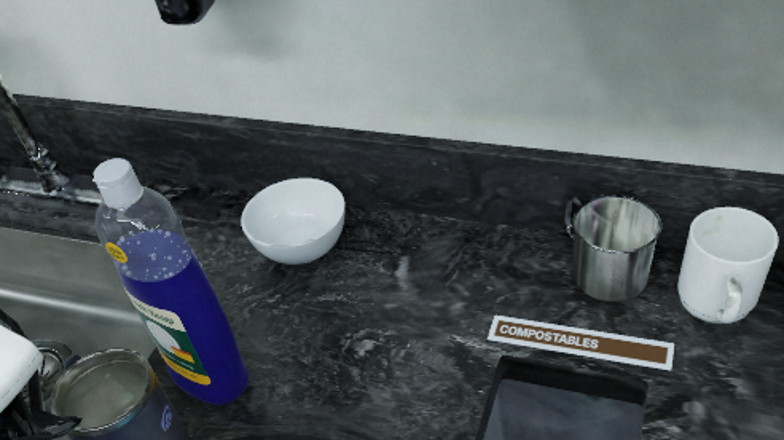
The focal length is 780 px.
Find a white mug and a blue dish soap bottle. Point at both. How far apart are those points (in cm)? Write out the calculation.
White mug: at (730, 252), depth ≈ 79.1 cm
Blue dish soap bottle: at (164, 295), depth ≈ 65.2 cm
Difference in the image plane ≈ 53.6 cm
Depth difference = 79.1 − 65.2 = 13.9 cm
Straight-line distance = √(difference in the image plane² + depth difference²) = √(53.6² + 13.9²) = 55.4 cm
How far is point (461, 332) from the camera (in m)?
0.80
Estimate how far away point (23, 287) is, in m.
1.12
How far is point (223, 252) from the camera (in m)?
0.93
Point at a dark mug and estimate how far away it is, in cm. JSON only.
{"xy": [112, 437], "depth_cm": 66.0}
